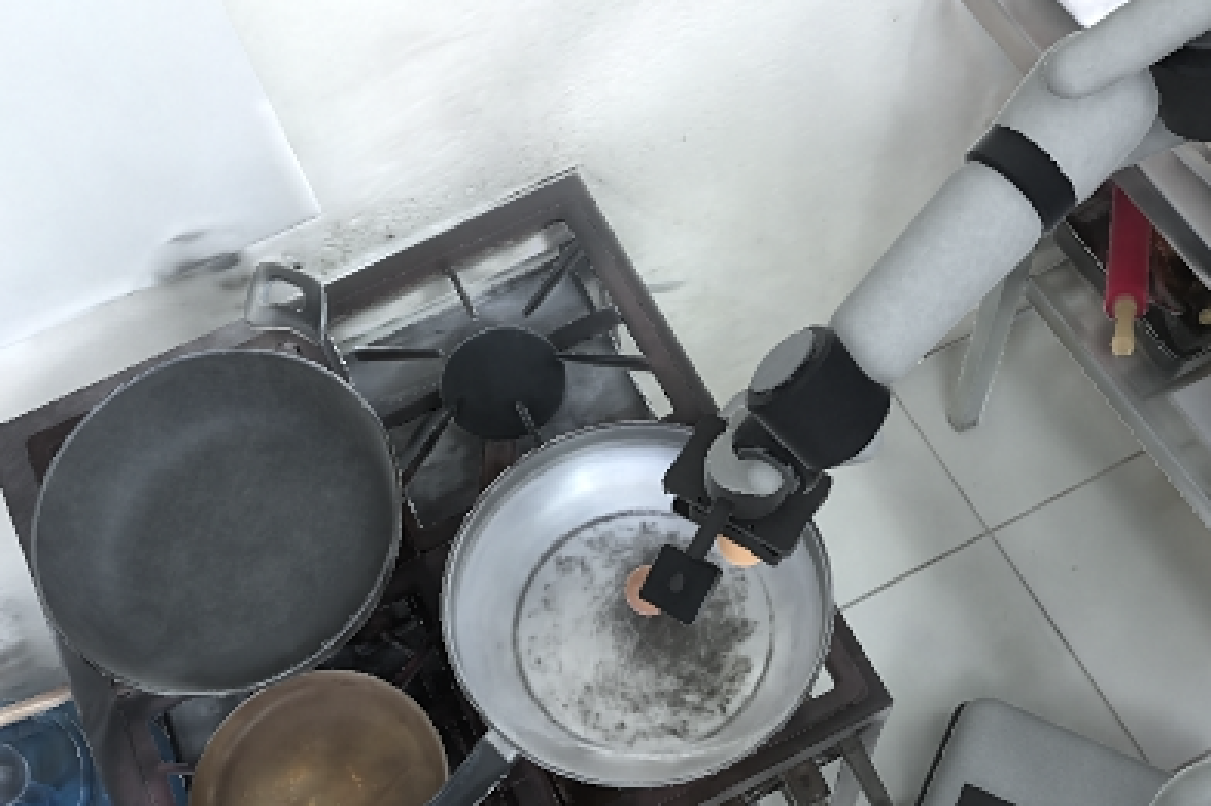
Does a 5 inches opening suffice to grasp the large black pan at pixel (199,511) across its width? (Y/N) N
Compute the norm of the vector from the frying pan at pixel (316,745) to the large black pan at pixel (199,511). 10.1 inches
